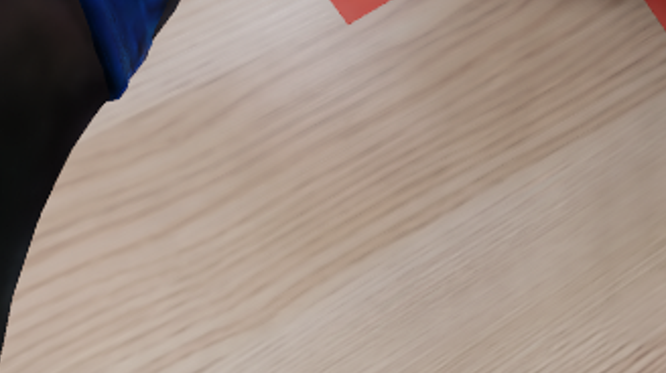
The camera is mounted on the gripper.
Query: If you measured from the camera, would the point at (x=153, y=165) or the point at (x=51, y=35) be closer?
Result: the point at (x=51, y=35)
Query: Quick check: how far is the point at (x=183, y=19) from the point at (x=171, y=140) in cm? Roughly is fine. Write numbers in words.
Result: four centimetres
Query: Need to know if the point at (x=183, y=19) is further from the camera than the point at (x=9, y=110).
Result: yes
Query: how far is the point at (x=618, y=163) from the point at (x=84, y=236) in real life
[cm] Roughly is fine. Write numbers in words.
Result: seventeen centimetres
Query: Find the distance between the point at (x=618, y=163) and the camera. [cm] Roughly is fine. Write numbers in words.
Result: thirty centimetres
